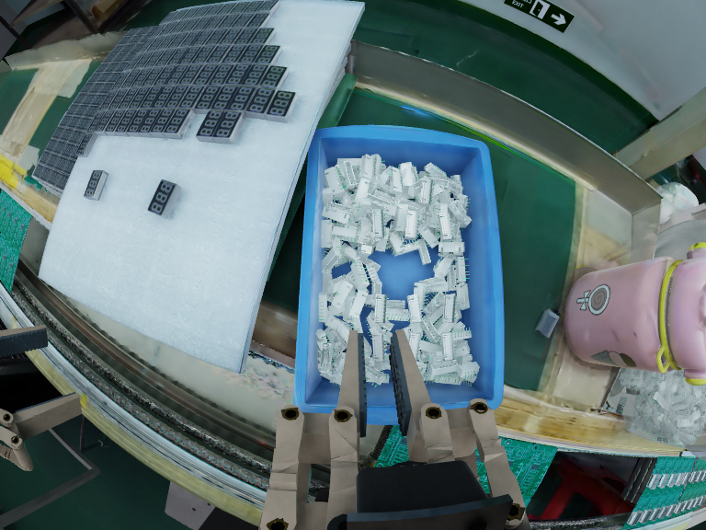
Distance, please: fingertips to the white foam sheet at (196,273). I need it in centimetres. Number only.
11.5
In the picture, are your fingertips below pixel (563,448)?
No.
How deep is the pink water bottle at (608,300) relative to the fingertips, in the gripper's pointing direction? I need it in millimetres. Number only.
23
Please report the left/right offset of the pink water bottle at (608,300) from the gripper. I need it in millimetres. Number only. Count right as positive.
184
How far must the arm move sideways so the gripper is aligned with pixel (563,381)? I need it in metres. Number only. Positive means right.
0.190
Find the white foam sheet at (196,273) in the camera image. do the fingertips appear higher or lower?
Lower.
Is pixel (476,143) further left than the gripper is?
No.
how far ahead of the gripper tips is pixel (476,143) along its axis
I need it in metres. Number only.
0.091
